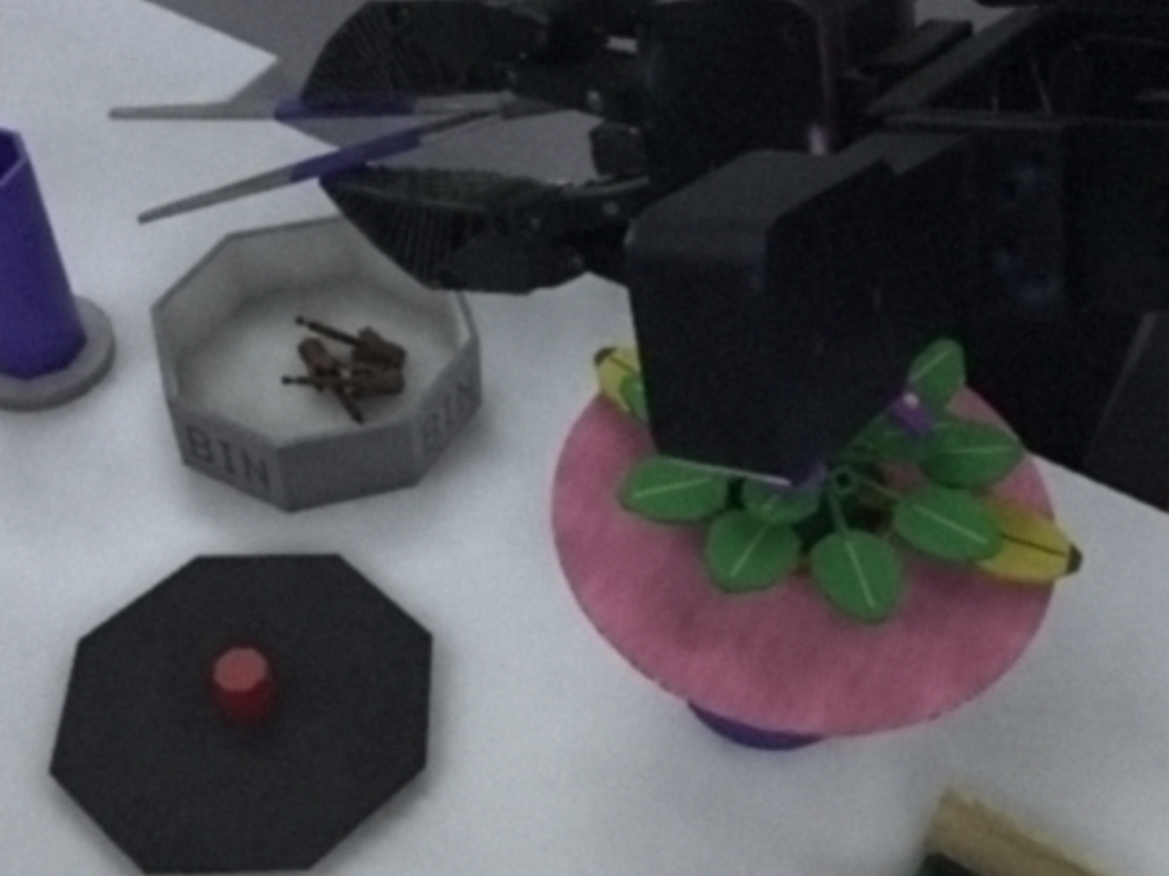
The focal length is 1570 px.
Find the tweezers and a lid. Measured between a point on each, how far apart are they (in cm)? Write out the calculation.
Tweezers: at (404, 139), depth ≈ 44.5 cm
Lid: at (213, 683), depth ≈ 66.0 cm
Offset in the image plane ≈ 22.5 cm
Depth offset = 66.0 - 44.5 = 21.5 cm
Straight-line distance = √(offset in the image plane² + depth offset²) = √(22.5² + 21.5²) = 31.1 cm
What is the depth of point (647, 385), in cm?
26.7
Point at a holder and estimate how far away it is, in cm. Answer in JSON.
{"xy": [6, 367], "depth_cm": 75.9}
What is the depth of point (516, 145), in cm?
210.9
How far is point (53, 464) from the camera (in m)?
0.743
